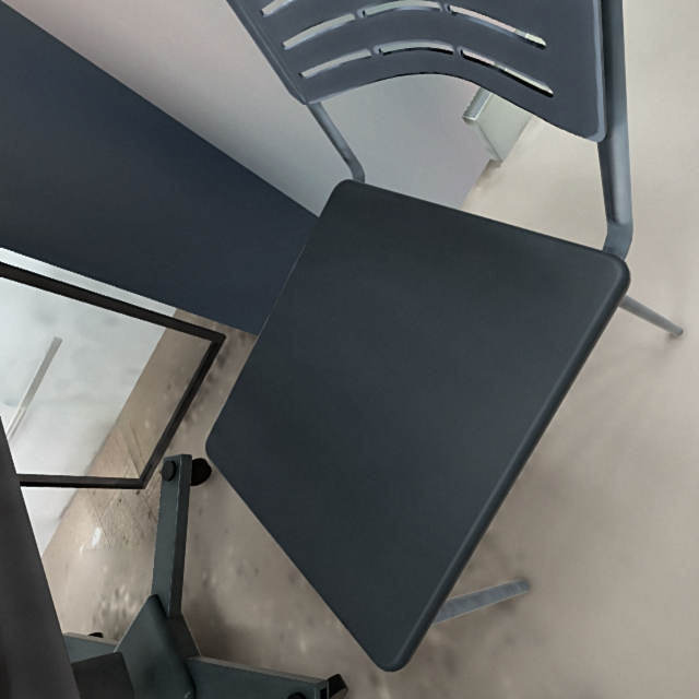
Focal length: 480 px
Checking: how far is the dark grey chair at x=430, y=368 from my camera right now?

~51.8 cm

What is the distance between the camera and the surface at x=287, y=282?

~69.8 cm

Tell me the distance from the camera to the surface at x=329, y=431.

~58.3 cm

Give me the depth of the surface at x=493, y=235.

~51.0 cm

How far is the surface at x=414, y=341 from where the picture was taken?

~53.9 cm

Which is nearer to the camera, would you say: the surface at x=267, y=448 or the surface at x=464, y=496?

the surface at x=464, y=496

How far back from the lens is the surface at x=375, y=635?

~48.3 cm

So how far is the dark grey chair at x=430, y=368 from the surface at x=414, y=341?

~4.0 cm

